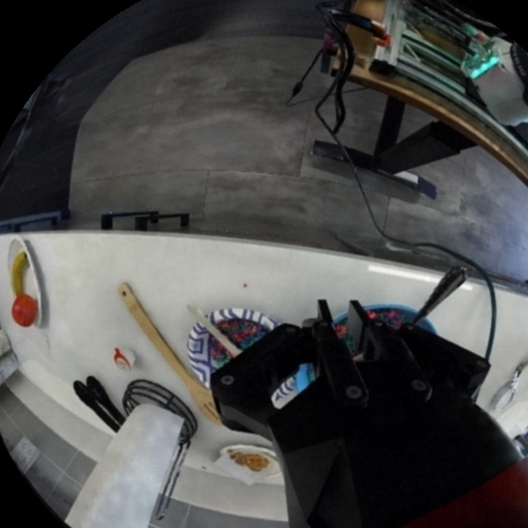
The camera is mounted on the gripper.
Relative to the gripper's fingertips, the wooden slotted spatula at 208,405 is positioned 180 millimetres left, 223 millimetres down and 97 millimetres forward.
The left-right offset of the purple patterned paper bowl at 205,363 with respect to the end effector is 154 millimetres left.
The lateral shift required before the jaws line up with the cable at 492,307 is 258 millimetres right.
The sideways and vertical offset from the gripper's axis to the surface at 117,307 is 315 millimetres left and 49 millimetres down.
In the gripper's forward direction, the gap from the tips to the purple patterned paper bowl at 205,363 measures 82 millimetres.
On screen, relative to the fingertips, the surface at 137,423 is lower.
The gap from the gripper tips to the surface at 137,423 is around 359 millimetres.
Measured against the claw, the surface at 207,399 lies left.
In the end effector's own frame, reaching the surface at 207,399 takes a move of 178 millimetres left, 208 millimetres down and 98 millimetres forward.
